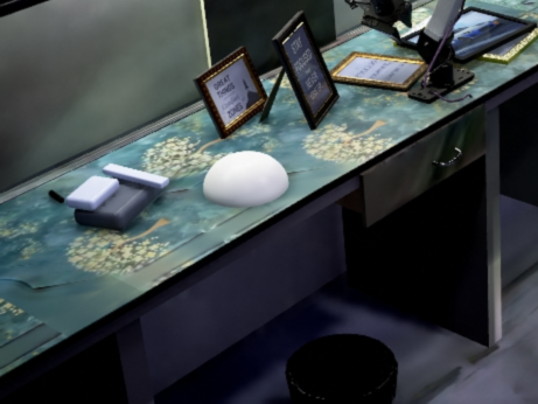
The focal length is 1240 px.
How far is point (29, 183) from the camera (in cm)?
281.2
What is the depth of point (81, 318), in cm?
232.3
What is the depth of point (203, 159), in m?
2.88
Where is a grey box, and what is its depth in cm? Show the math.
Position in the image: (97, 202)
Edge pixels: (81, 225), (142, 171)
Size in the image = √((142 − 81)² + (225 − 171)²) = 81 px
Real size ≈ 17.6 cm
Distance = focal length × real size ÷ size in the image = 1240 × 17.6 ÷ 81 = 269.4 cm
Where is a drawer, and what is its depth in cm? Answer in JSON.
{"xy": [372, 193], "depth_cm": 286.4}
